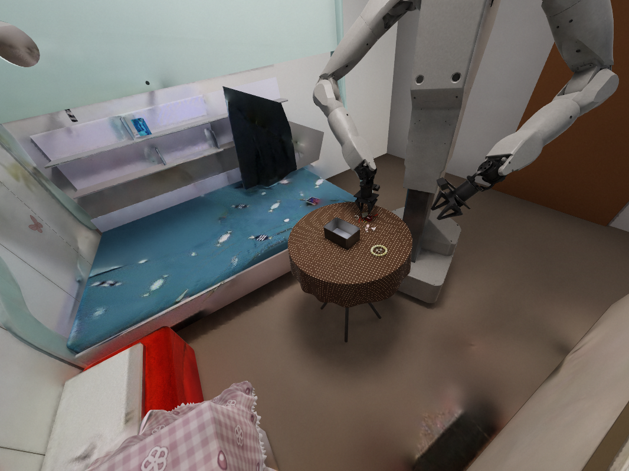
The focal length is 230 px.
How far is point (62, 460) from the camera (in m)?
0.852
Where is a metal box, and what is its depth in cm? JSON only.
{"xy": [343, 233], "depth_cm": 111.8}
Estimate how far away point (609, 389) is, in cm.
59.1
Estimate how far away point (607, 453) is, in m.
0.442
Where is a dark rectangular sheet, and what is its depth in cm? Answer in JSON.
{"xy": [251, 132], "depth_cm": 182.7}
